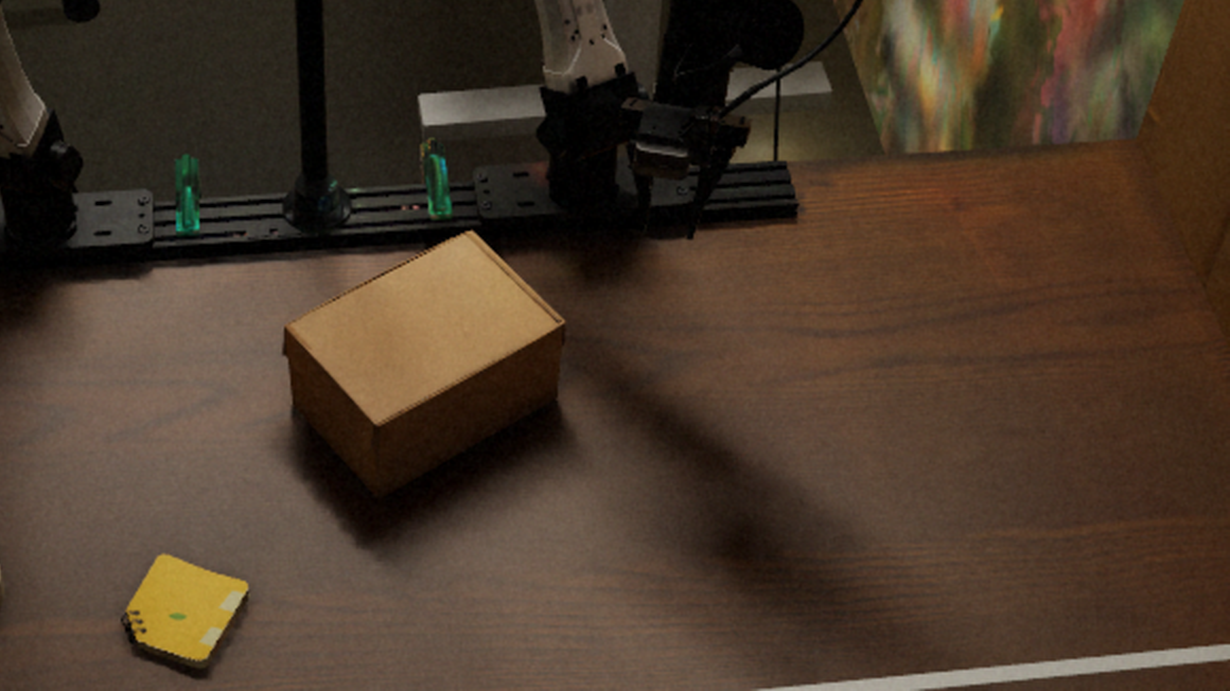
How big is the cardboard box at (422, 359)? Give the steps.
Real span: about 22.2 cm
Opposite edges: (311, 423), (538, 294)
Span in the image = sqrt((538 - 311)^2 + (423 - 294)^2) = 261 px
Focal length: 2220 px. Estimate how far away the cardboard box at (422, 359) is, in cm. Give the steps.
Depth = focal length * real span / span in the image = 2220 * 22.2 / 261 = 188.8 cm
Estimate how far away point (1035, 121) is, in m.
2.609
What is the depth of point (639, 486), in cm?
186.5
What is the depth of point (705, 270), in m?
2.044
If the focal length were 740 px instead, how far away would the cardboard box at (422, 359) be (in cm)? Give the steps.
Depth = focal length * real span / span in the image = 740 * 22.2 / 261 = 62.9 cm
